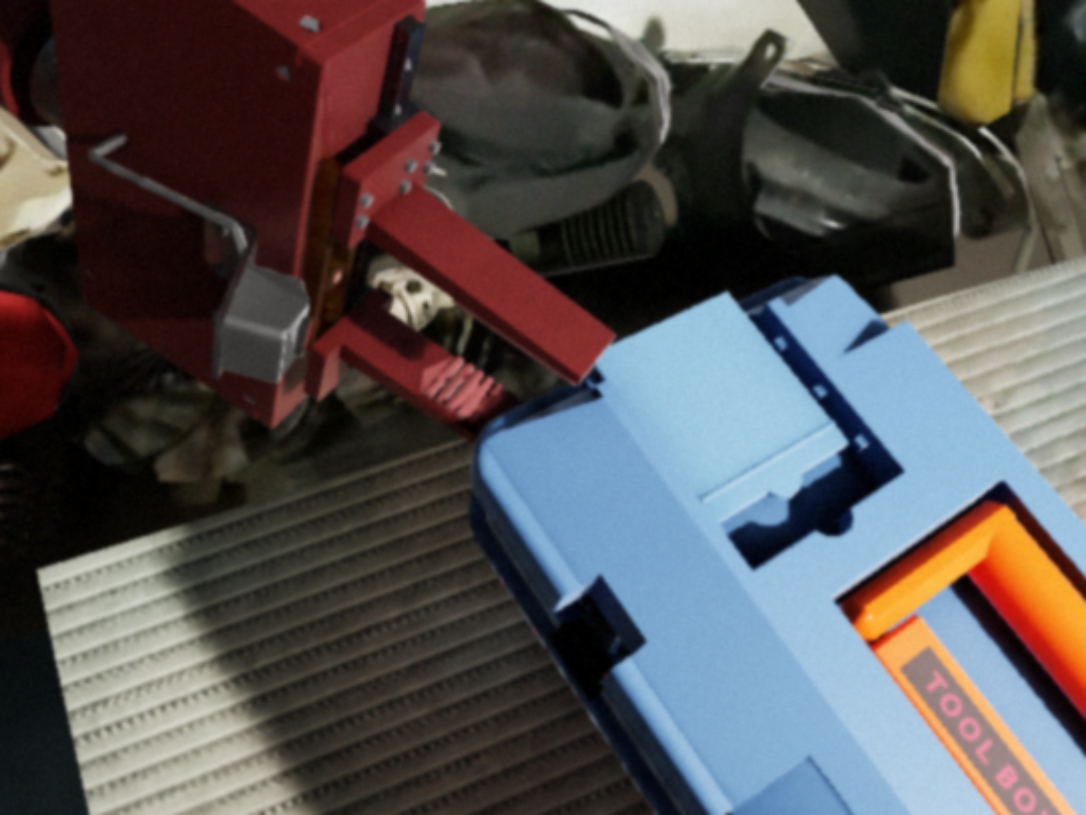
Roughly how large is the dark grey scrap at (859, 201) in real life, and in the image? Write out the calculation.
Actual size ≈ 23.1 cm
Edge pixels: (714, 85), (942, 268)
Size in the image = √((942 - 714)² + (268 - 85)²) = 292 px
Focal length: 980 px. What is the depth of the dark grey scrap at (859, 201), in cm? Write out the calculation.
Distance from the camera = focal length × actual size / size in the image = 980 × 23.1 / 292 = 77.5 cm
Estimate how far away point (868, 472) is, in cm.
33.3
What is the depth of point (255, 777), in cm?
41.5
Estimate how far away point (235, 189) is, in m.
0.275
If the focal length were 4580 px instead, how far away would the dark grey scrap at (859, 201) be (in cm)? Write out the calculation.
Distance from the camera = focal length × actual size / size in the image = 4580 × 23.1 / 292 = 362.3 cm
